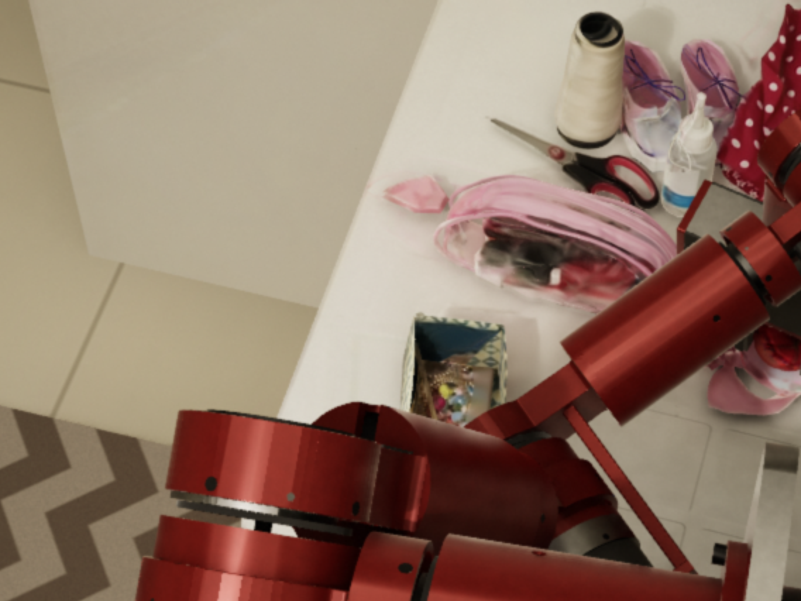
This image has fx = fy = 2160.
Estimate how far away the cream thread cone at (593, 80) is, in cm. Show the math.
True size ≈ 4.7 cm
Edge pixels: (562, 79), (621, 81)
Size in the image = sqrt((621 - 562)^2 + (81 - 79)^2) = 59 px
Distance = focal length * true size / size in the image = 2160 * 4.7 / 59 = 172.1 cm
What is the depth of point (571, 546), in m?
1.234
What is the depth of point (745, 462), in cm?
158.9
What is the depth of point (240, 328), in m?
2.534
